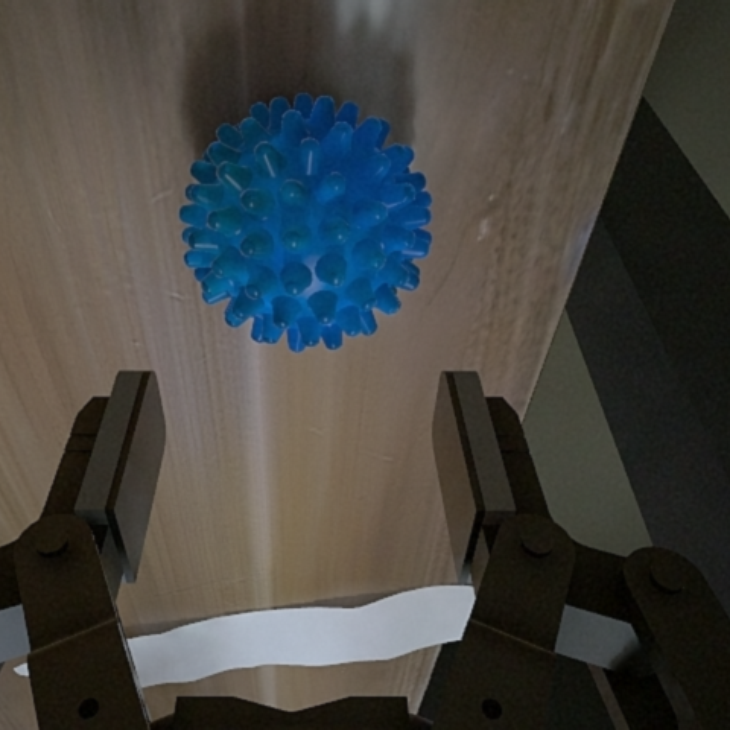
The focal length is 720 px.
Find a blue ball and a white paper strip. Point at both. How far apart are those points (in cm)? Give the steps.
Blue ball: pixel (304, 262), depth ≈ 17.1 cm
White paper strip: pixel (285, 639), depth ≈ 45.4 cm
Difference in the image plane ≈ 19.8 cm
Depth difference = 45.4 − 17.1 = 28.3 cm
Total distance = √(difference in the image plane² + depth difference²) = √(19.8² + 28.3²) = 34.5 cm
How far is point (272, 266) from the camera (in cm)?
17.2
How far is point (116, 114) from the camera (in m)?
0.206
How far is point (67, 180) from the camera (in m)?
0.221
